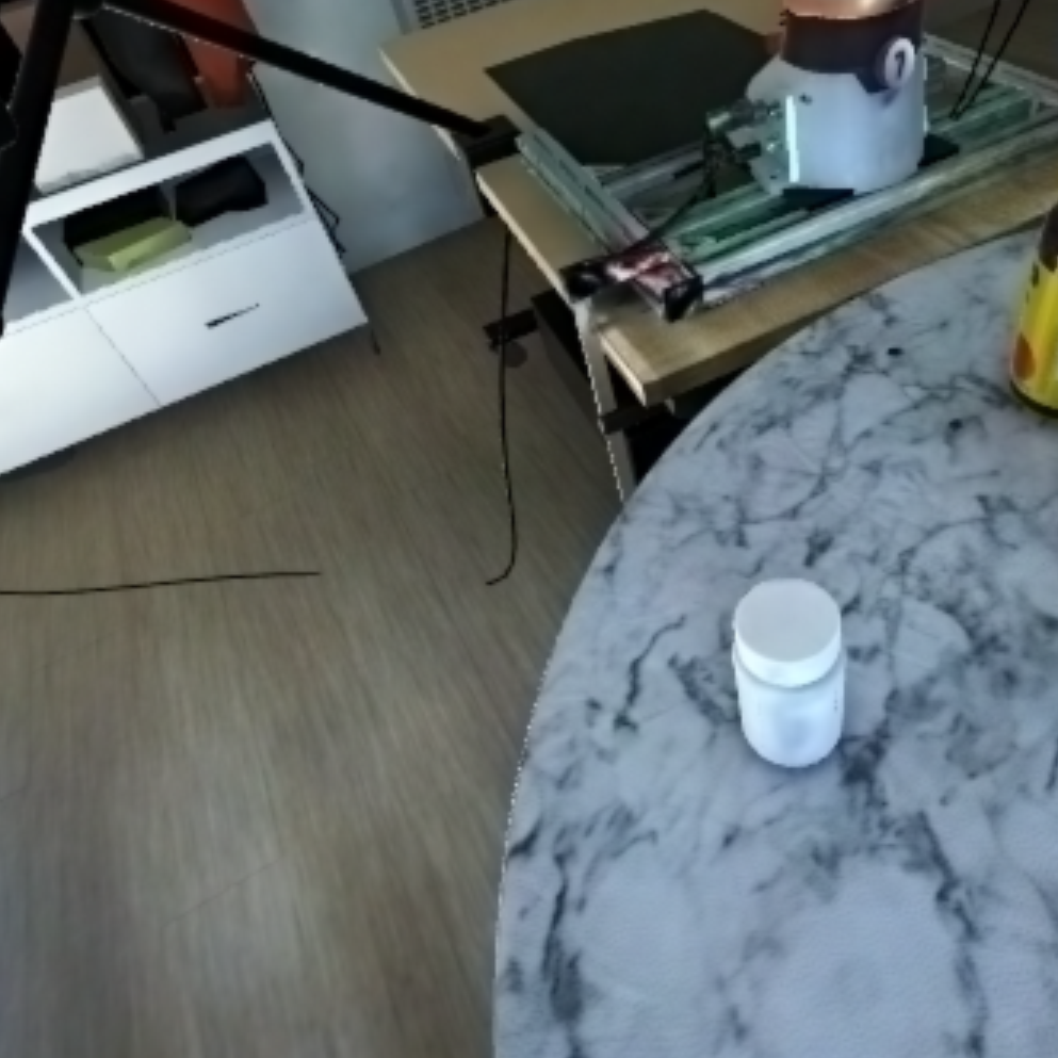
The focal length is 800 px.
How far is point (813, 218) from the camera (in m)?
0.742
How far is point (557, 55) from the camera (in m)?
1.240
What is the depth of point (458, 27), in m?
1.421
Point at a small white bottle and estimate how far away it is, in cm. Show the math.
Pixel: (791, 711)
Edge pixels: (741, 706), (843, 700)
Apparent size = √((843 - 741)² + (706 - 700)²) = 102 px
Physical size ≈ 4.7 cm
Distance from the camera = focal length · physical size / apparent size = 800 · 4.7 / 102 = 36.9 cm
